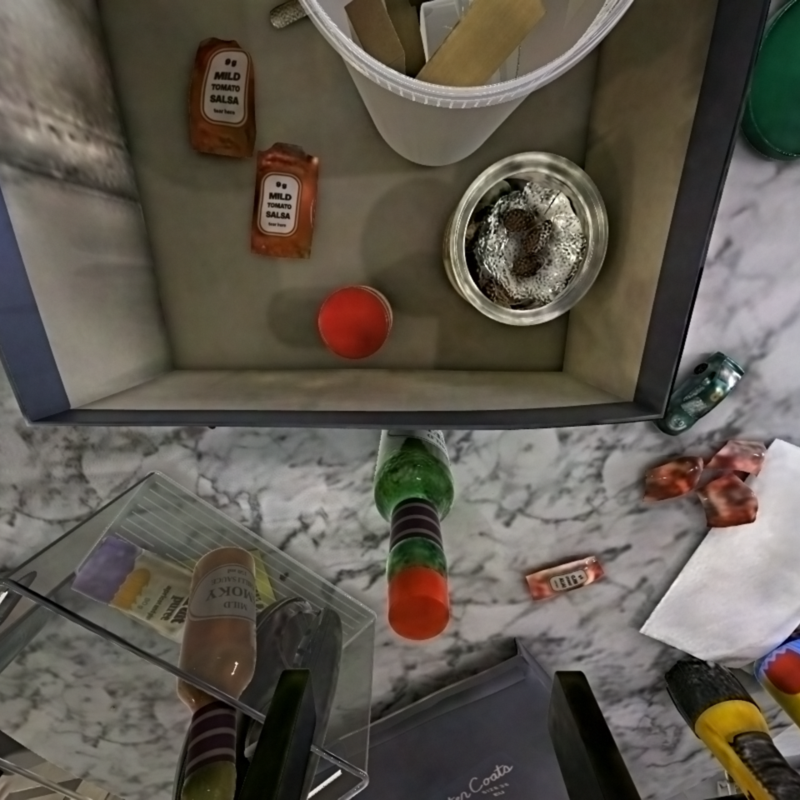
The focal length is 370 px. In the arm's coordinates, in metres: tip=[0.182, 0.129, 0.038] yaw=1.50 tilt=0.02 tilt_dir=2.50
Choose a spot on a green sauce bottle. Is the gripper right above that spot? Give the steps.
Green sauce bottle: at (429, 485)
Spot straight below the gripper: (418, 487)
Offset right in the image: about 0.006 m
Offset up in the image: about -0.001 m
Image right, in the arm's axes = (cos(yaw), sin(yaw)) = (cos(1.50), sin(1.50)) = (0.071, 0.997)
Image up, in the arm's axes = (-sin(yaw), cos(yaw)) = (-0.997, 0.071)
Move = offset right * image right + offset up * image up = 0.006 * (0.071, 0.997) + (-0.001) * (-0.997, 0.071) = (0.001, 0.006) m
Goal = tip + move = (0.182, 0.129) + (0.001, 0.006) = (0.183, 0.135) m
Distance to move = sqrt(0.001^2 + 0.006^2) = 0.006 m
Lined up (within 0.02 m)? 0.006 < 0.02, so yes
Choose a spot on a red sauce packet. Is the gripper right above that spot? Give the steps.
Red sauce packet: at (298, 170)
Spot straight below the gripper: (418, 487)
Offset right in the image: about -0.076 m
Offset up in the image: about 0.174 m
Image right, in the arm's axes = (cos(yaw), sin(yaw)) = (cos(1.50), sin(1.50)) = (0.071, 0.997)
Image up, in the arm's axes = (-sin(yaw), cos(yaw)) = (-0.997, 0.071)
Move = offset right * image right + offset up * image up = -0.076 * (0.071, 0.997) + 0.174 * (-0.997, 0.071) = (-0.179, -0.063) m
Goal = tip + move = (0.182, 0.129) + (-0.179, -0.063) = (0.003, 0.066) m
Distance to move = sqrt((-0.179)^2 + (-0.063)^2) = 0.190 m
Lined up (within 0.02 m)? 0.190 >= 0.02, so no
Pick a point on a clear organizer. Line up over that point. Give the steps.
Clear organizer: at (193, 577)
Spot straight below the gripper: (418, 487)
Offset right in the image: about -0.157 m
Offset up in the image: about -0.093 m
Image right, in the arm's axes = (cos(yaw), sin(yaw)) = (cos(1.50), sin(1.50)) = (0.071, 0.997)
Image up, in the arm's axes = (-sin(yaw), cos(yaw)) = (-0.997, 0.071)
Move = offset right * image right + offset up * image up = -0.157 * (0.071, 0.997) + (-0.093) * (-0.997, 0.071) = (0.082, -0.163) m
Goal = tip + move = (0.182, 0.129) + (0.082, -0.163) = (0.264, -0.034) m
Distance to move = sqrt(0.082^2 + (-0.163)^2) = 0.182 m
Lined up before moving (within 0.02 m)? 0.182 >= 0.02, so no
